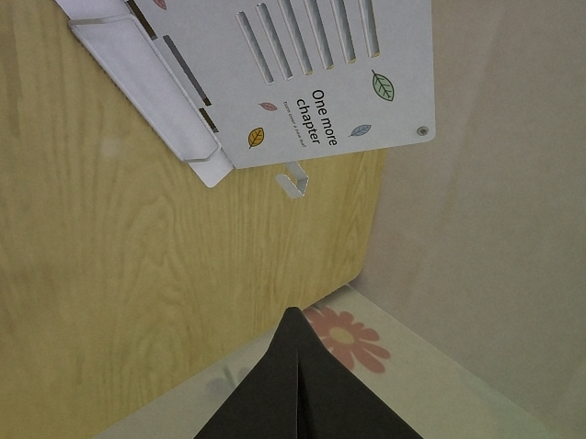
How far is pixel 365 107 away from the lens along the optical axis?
0.23 meters

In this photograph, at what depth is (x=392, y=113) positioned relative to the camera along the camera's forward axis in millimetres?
229

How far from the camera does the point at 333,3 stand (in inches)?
7.02

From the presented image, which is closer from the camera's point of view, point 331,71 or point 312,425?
point 312,425

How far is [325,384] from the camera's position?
2.43 inches

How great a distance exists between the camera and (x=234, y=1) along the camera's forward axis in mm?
188

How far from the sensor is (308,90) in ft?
0.74

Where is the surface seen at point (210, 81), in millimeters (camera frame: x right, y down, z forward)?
(-65, -110, 238)

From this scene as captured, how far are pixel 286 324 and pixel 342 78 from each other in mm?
183

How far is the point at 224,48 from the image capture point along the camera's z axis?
0.700ft

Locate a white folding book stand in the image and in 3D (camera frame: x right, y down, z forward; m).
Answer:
(213, 20), at (-0.053, -0.133, 0.200)

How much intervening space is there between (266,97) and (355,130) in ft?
0.25

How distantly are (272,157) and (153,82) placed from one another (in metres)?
0.12

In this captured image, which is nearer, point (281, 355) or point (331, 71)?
point (281, 355)

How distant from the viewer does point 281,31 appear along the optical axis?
197 mm

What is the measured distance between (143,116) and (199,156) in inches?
2.38

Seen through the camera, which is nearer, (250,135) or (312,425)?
(312,425)

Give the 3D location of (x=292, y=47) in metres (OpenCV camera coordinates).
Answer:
(-0.001, -0.117, 0.204)
